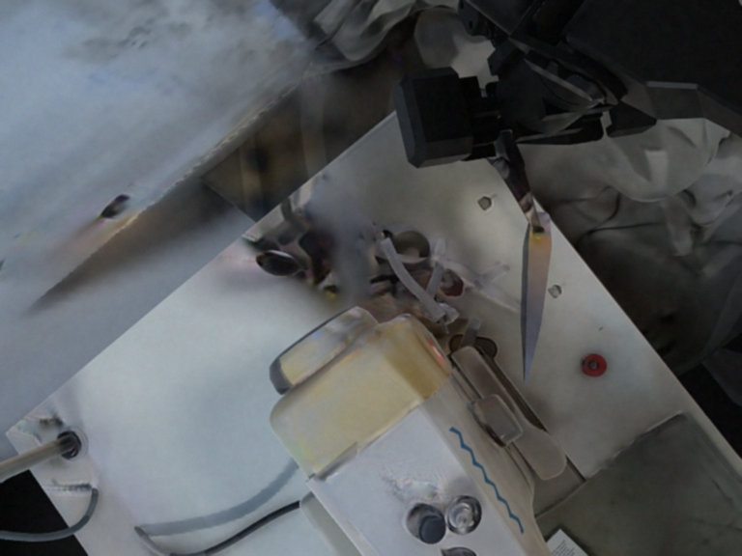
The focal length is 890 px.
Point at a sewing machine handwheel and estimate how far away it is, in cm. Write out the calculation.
Position in the image: (296, 356)
Opposite edges: (271, 382), (367, 310)
Apparent size = sqrt((367 - 271)**2 + (382 - 310)**2) = 120 px
Real size ~ 8.6 cm
Distance from the camera = focal length * real size / apparent size = 890 * 8.6 / 120 = 63.8 cm
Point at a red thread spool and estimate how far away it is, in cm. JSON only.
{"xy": [598, 358], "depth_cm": 77.1}
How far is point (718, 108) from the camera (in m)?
0.42
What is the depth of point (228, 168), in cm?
95.7
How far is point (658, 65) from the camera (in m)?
0.42
